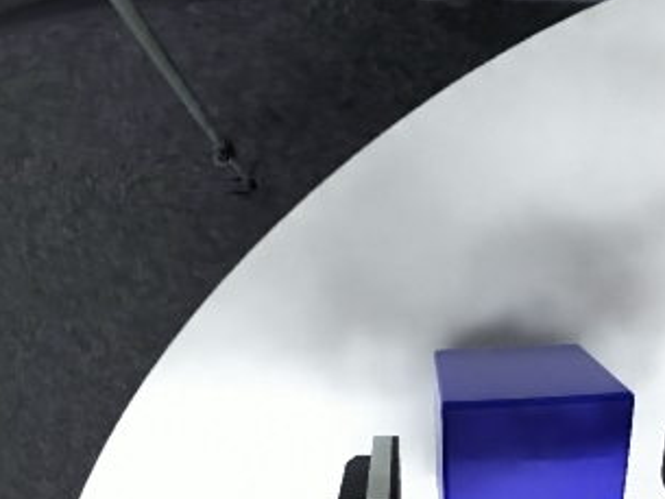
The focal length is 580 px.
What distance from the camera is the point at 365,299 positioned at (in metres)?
0.18

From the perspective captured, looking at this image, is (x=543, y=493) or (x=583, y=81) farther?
(x=583, y=81)

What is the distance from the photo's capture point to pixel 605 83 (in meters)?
0.16

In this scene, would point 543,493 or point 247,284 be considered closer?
point 543,493

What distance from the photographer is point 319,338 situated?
184 millimetres

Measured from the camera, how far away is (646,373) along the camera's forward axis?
6.76 inches

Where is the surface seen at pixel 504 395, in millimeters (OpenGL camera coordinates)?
(41, -35, -131)

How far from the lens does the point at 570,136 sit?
0.550 ft

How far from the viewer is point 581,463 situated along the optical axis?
126 millimetres

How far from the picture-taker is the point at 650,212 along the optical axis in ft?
0.55

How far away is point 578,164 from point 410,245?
5.9cm

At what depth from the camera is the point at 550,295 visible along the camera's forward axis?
173mm

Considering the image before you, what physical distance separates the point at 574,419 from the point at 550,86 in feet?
0.34

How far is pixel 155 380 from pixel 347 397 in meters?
0.07

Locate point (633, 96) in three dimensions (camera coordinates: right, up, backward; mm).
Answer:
(95, 51, -163)

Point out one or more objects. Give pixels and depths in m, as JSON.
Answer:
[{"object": "blue cube", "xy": [554, 419], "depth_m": 0.126}]

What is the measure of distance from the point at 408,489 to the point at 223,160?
0.64m
